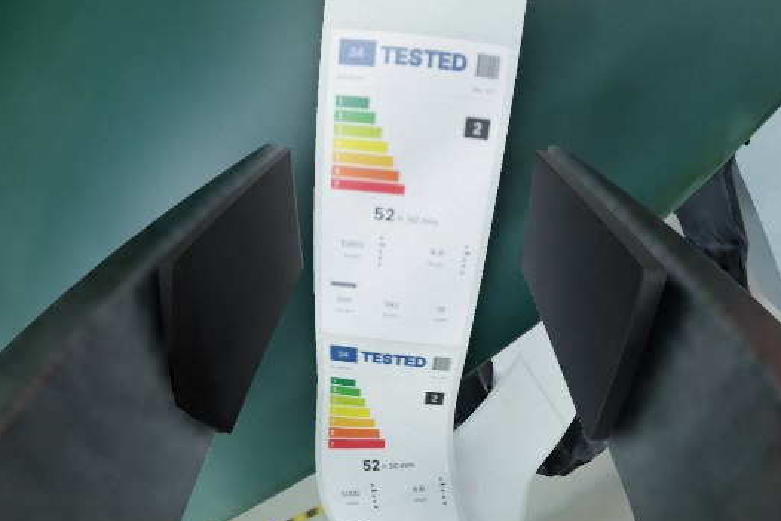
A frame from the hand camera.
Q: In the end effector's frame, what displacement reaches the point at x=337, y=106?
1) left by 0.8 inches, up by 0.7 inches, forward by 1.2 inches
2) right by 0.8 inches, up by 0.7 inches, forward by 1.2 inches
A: 1
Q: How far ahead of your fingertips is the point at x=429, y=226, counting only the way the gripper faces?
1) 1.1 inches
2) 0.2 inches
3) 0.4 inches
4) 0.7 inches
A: 1
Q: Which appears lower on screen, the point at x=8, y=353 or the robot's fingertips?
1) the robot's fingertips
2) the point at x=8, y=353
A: 2
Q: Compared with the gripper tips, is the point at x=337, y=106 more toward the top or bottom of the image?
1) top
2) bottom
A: 1
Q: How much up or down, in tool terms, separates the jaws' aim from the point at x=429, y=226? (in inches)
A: Down by 0.7 inches.
